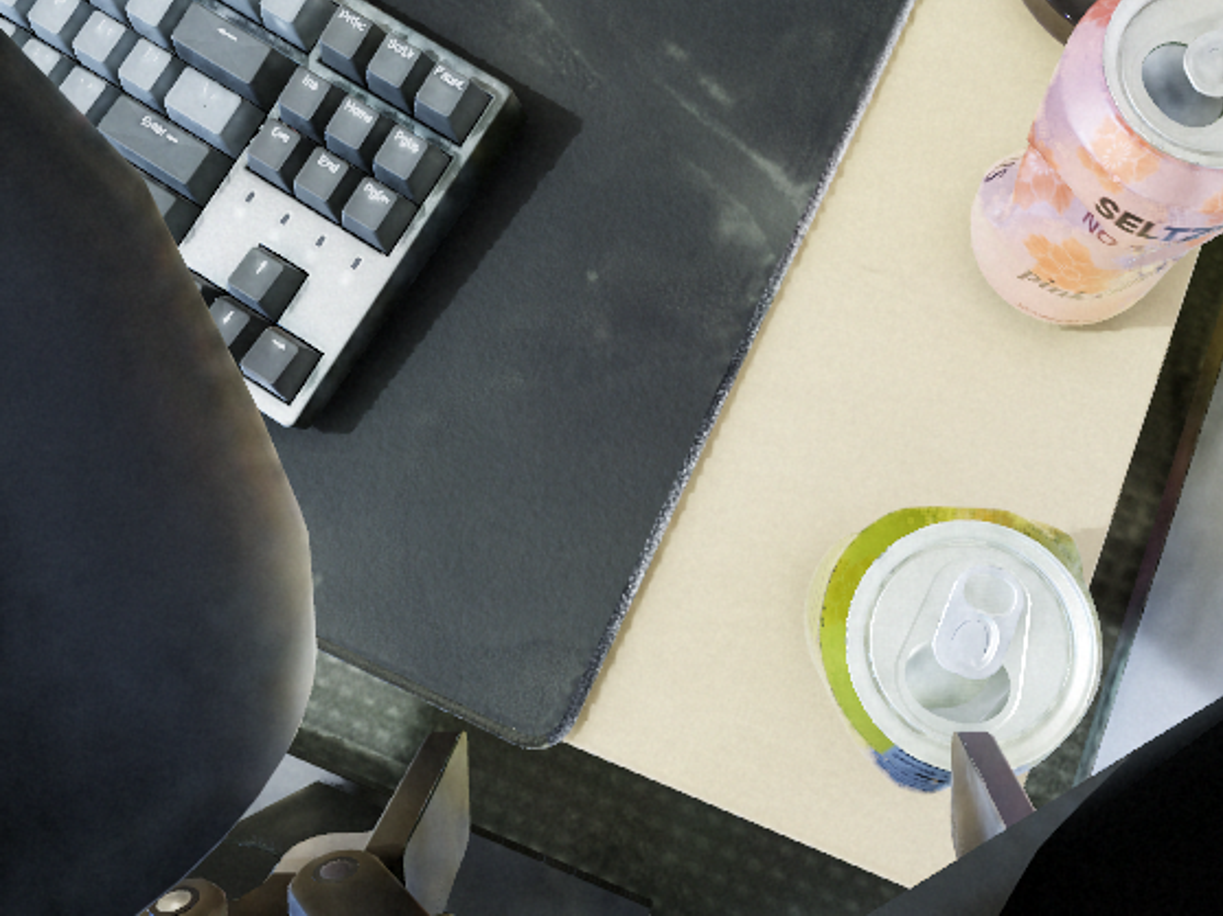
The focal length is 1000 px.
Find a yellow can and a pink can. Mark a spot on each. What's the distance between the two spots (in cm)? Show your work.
Yellow can: pixel (1015, 614), depth ≈ 21.8 cm
Pink can: pixel (1173, 150), depth ≈ 23.2 cm
Offset in the image plane ≈ 11.2 cm
Depth offset = 23.2 − 21.8 = 1.4 cm
Straight-line distance = √(offset in the image plane² + depth offset²) = √(11.2² + 1.4²) = 11.3 cm
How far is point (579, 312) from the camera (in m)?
0.345
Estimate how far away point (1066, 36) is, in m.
0.357
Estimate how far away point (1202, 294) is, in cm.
115.7
